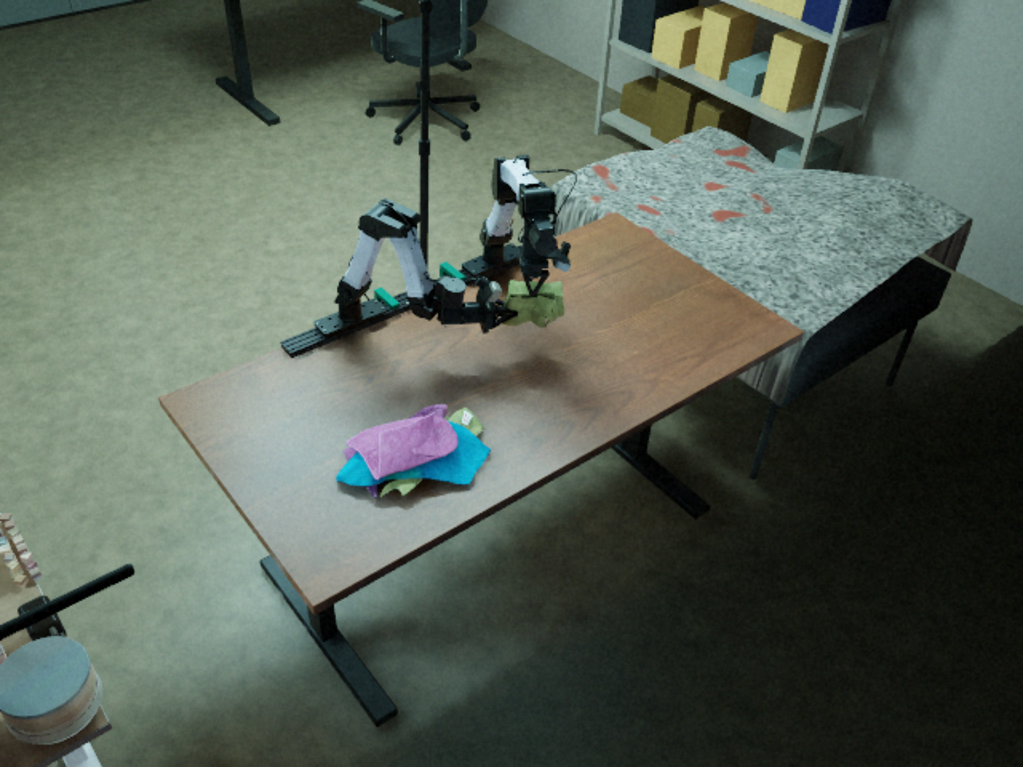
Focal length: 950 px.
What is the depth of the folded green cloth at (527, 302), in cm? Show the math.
Physical span ≈ 15.9 cm
Edge pixels: (505, 302), (564, 304)
Span in the image = sqrt((564 - 505)^2 + (304 - 302)^2) = 59 px
Depth = focal length * physical span / span in the image = 950 * 15.9 / 59 = 256.0 cm
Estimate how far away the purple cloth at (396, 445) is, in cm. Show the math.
Physical span ≈ 22.7 cm
Edge pixels: (362, 456), (453, 428)
Span in the image = sqrt((453 - 362)^2 + (456 - 428)^2) = 95 px
Depth = focal length * physical span / span in the image = 950 * 22.7 / 95 = 227.0 cm
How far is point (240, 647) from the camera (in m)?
2.744
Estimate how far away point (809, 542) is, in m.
3.123
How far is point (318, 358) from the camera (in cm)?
258.1
